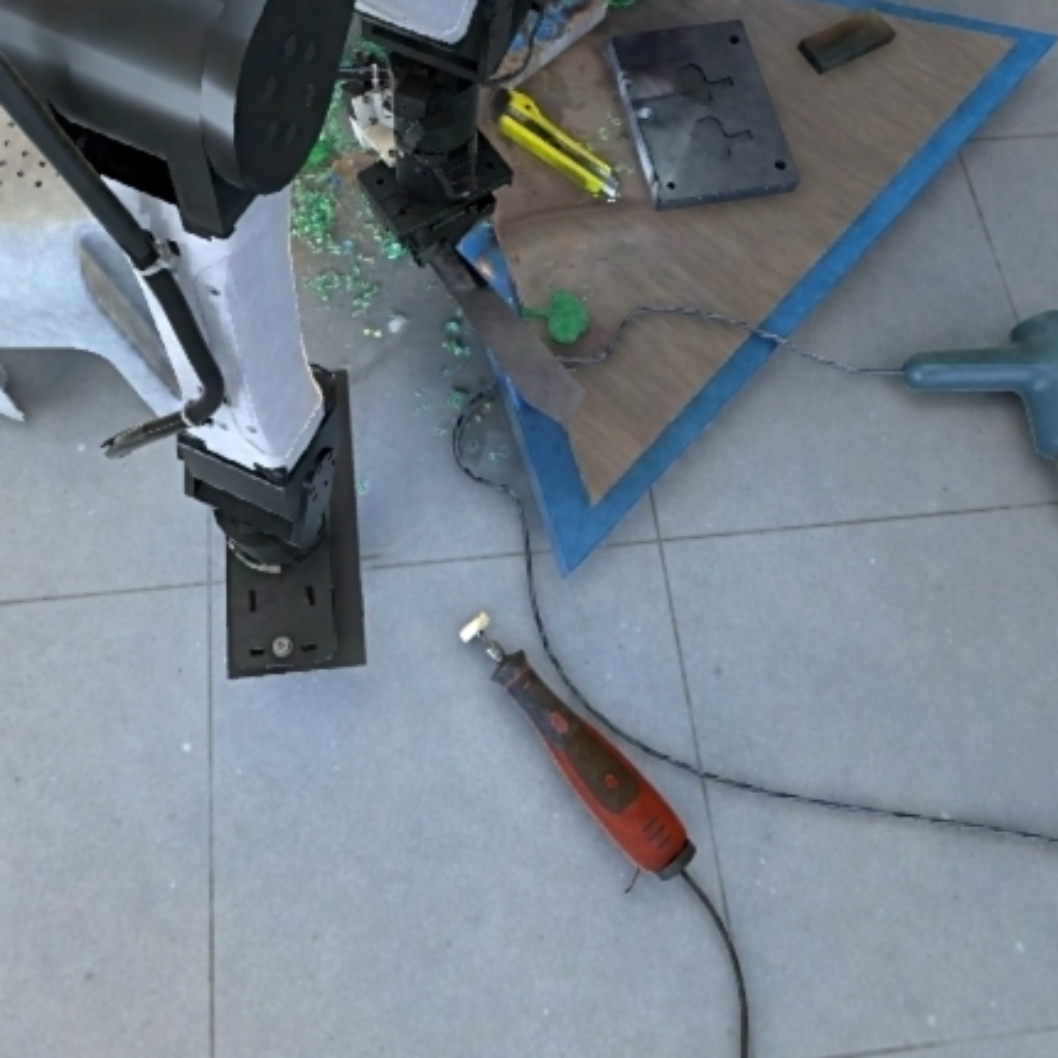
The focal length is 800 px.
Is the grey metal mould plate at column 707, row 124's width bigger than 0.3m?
Nope.
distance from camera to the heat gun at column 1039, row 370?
0.726m, roughly.
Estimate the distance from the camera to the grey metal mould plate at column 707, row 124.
Estimated at 0.784m.
